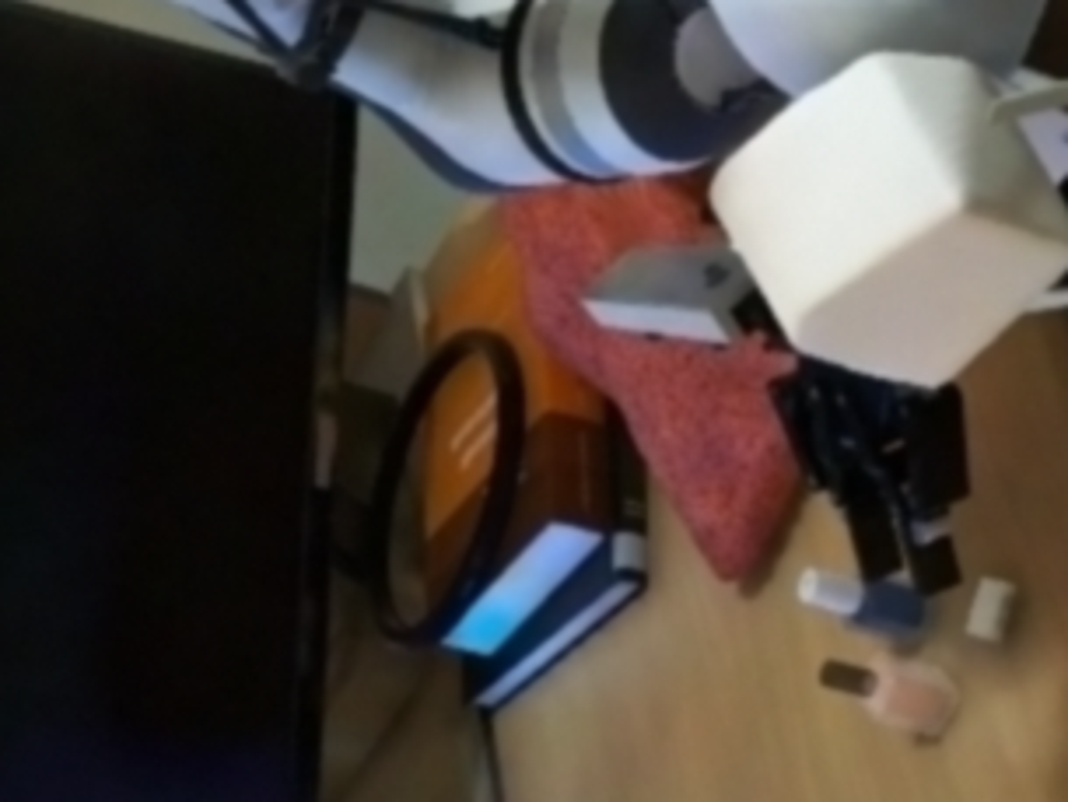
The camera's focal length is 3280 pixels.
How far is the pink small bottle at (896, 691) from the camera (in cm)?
164.0
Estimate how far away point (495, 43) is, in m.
1.445
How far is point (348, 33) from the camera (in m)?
1.426
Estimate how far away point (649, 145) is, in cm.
140.9
